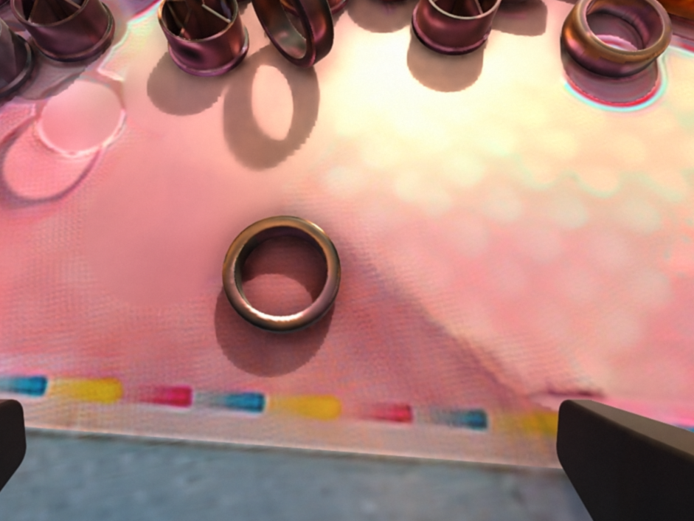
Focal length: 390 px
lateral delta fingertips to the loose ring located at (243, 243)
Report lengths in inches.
0.7 in left
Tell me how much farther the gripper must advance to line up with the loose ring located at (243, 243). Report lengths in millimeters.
48 mm
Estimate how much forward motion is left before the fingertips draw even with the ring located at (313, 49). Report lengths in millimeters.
64 mm
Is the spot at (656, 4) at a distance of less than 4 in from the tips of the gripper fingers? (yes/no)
no
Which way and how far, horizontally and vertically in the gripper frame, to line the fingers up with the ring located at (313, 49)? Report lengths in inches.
0.1 in right; 3.3 in up
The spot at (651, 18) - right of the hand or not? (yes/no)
yes
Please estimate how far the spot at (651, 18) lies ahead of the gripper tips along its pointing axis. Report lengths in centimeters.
8.3 cm
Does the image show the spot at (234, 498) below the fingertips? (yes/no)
yes
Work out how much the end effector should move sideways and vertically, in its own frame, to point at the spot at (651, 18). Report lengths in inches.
4.7 in right; 4.0 in up
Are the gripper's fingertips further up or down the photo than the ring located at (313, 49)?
down
